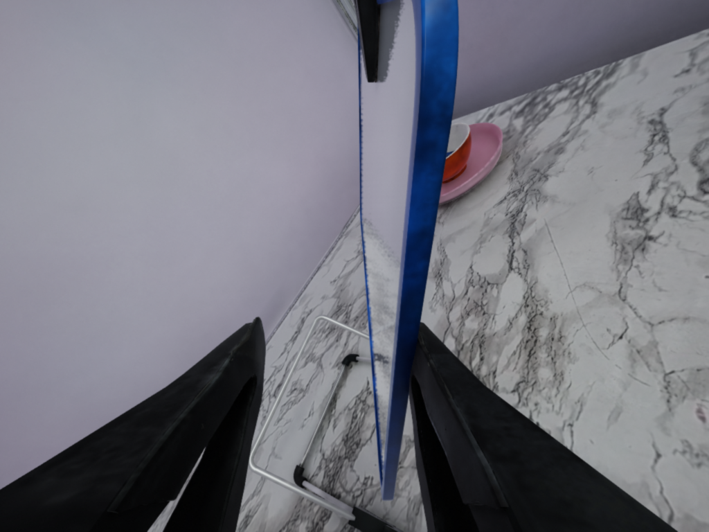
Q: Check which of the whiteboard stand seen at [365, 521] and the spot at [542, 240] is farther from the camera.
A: the spot at [542, 240]
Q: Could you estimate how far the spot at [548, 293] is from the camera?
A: approx. 13 inches
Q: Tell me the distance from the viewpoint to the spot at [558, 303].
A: approx. 12 inches
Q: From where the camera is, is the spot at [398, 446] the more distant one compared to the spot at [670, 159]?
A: no
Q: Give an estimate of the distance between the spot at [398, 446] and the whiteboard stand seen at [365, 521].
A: approx. 8 inches
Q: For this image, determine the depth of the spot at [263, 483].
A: approx. 16 inches
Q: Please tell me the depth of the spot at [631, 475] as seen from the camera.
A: approx. 8 inches
